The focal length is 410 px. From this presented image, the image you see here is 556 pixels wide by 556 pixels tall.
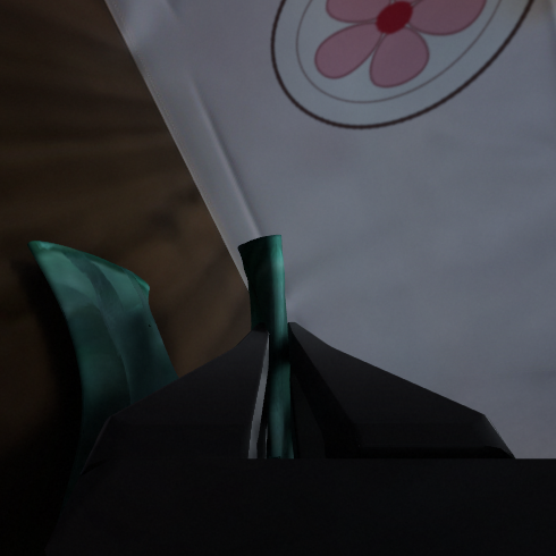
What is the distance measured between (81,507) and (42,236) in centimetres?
13.8

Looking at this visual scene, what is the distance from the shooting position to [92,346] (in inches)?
5.15

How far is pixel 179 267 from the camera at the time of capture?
0.24m

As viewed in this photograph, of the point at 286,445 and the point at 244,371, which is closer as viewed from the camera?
the point at 244,371

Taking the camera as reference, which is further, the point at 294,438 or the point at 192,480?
the point at 294,438

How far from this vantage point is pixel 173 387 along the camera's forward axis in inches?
2.50

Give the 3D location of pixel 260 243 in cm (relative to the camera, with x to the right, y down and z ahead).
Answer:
(-0.5, -0.9, 10.9)

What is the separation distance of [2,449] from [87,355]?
0.03 meters

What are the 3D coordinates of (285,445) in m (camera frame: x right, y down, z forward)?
(0.002, 0.043, 0.106)

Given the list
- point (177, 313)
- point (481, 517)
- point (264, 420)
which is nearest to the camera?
point (481, 517)

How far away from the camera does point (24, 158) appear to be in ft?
0.52

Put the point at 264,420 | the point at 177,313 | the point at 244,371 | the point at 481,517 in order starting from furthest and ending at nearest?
the point at 177,313, the point at 264,420, the point at 244,371, the point at 481,517

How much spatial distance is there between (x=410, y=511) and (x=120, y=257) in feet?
0.58

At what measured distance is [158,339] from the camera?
176mm

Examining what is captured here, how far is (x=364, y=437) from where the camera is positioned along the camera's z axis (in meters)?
0.05

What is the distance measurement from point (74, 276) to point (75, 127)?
100 mm

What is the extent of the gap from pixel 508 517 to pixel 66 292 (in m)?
0.13

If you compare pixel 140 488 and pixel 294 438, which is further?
pixel 294 438

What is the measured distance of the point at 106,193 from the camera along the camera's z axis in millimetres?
199

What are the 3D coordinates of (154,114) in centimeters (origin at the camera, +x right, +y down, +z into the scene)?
(-8.8, -11.6, 28.4)

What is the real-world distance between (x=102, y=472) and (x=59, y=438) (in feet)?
0.35

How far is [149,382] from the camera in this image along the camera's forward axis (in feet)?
0.50

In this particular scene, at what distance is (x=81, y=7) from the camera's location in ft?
0.79
